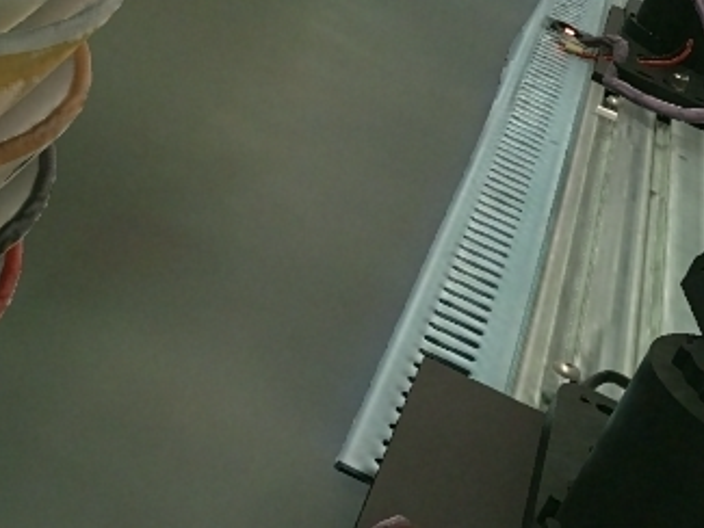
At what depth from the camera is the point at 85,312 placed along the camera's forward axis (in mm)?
472

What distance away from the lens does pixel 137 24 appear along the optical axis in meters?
0.710

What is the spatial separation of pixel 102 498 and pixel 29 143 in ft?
0.623

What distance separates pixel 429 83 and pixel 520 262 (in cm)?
19.1

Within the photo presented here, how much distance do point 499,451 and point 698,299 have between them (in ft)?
0.287

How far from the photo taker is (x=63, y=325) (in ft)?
1.510

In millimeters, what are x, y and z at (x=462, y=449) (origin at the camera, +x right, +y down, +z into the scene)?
(31, 52, 473)

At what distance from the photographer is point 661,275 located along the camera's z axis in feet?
2.276

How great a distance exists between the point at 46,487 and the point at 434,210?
29.3 cm

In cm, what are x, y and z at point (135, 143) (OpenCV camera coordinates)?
(-7.8, -4.3, 59.4)

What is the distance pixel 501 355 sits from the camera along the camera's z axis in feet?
1.818

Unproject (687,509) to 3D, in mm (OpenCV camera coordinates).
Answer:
(76, 56, 386)

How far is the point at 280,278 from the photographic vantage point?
1.785 feet

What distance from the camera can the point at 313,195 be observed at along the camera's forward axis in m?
0.618

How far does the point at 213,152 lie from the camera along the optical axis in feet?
2.022

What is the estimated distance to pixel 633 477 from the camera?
1.296 ft
